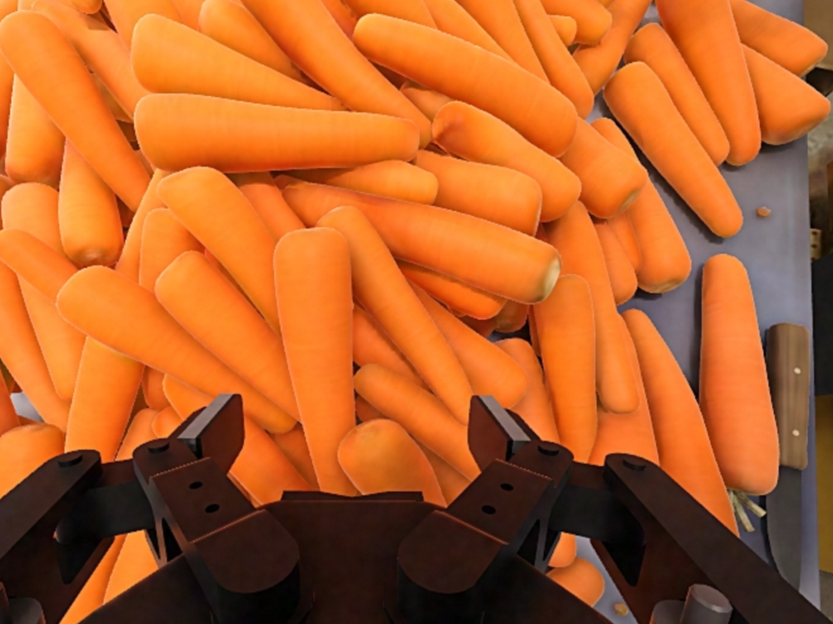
(1) To line the hand up with the carrot at pixel (536, 99), how far left or right, and how far up or down? Use cm. Tell me briefly.
Solution: Roughly 12.9 cm to the right and 16.6 cm up.
(2) Per the end effector's camera, does it need to go up or down to point at the point at (697, 283)? Answer in a sentence.
Solution: The gripper should go up.
(3) Can you tell me the distance from the gripper's fingers to the loose carrot at pixel (733, 329)? Use cm. Tell me briefly.
Solution: Approximately 33.2 cm.
(4) Which gripper-frame move puts the fingers right at the point at (223, 5)? Use cm. Answer in a sentence.
Solution: The move is 8.9 cm to the left, 21.6 cm up and 16.4 cm forward.
(5) How far are the fingers' ends from the point at (617, 207)? Use cm. Tell me briefly.
Solution: Approximately 29.9 cm.
(6) How far do I shift left or right to line up with the point at (697, 283)? Use cm. Tell me briefly.
Solution: 30.6 cm to the right, roughly.
